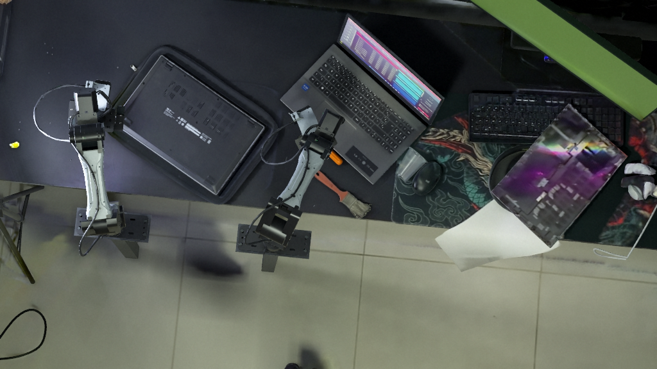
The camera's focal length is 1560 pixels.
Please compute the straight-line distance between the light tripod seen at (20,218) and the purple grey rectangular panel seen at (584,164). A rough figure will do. Between the light tripod seen at (20,218) and the purple grey rectangular panel seen at (584,164), the distance is 183 cm.
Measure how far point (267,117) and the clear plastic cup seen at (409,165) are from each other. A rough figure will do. The 3D distance between point (267,117) and the clear plastic cup seen at (409,165) comes to 43 cm.
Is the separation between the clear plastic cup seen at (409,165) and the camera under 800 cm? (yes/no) yes
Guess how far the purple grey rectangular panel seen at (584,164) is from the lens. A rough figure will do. The purple grey rectangular panel seen at (584,164) appears at a camera distance of 445 cm.
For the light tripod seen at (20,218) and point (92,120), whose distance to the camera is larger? Comparing the light tripod seen at (20,218) with point (92,120), the object at greater depth is the light tripod seen at (20,218).
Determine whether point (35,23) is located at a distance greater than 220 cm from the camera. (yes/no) yes
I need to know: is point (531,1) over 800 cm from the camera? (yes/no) no
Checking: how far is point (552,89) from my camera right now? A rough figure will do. The camera sees point (552,89) at a depth of 455 cm.
